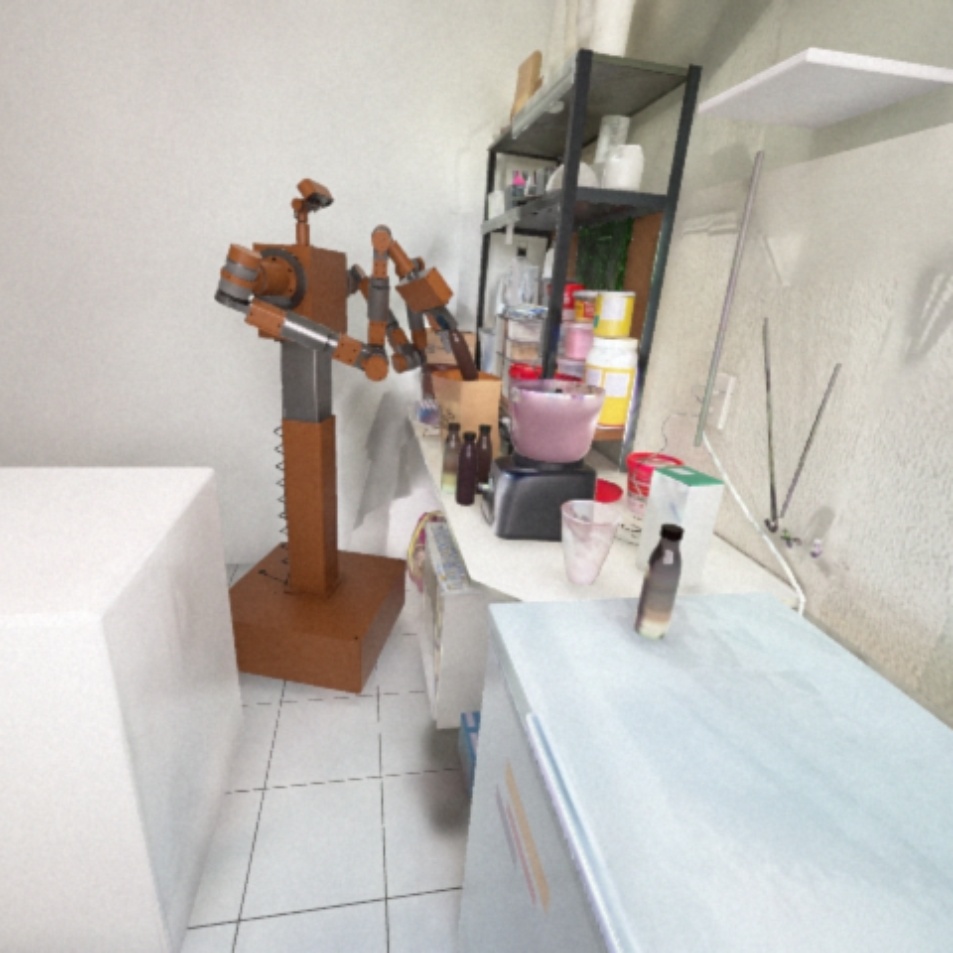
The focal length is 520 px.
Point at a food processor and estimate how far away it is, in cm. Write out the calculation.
Pixel: (525, 491)
Edges: (532, 539), (540, 460)
Span in pixels = √((540 - 532)² + (539 - 460)²) = 79 px
Physical span ≈ 16.7 cm
Distance = focal length × physical span / span in pixels = 520 × 16.7 / 79 = 109.9 cm
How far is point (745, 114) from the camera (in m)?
0.878
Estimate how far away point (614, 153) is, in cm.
129.6
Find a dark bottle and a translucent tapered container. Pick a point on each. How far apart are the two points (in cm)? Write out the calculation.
Dark bottle: pixel (465, 473), depth ≈ 124.3 cm
Translucent tapered container: pixel (592, 550), depth ≈ 90.1 cm
Offset in the image plane ≈ 25.0 cm
Depth offset = 124.3 - 90.1 = 34.2 cm
Straight-line distance = √(offset in the image plane² + depth offset²) = √(25.0² + 34.2²) = 42.4 cm
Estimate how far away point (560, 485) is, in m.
1.086
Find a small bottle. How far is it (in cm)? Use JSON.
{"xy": [652, 610], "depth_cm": 77.5}
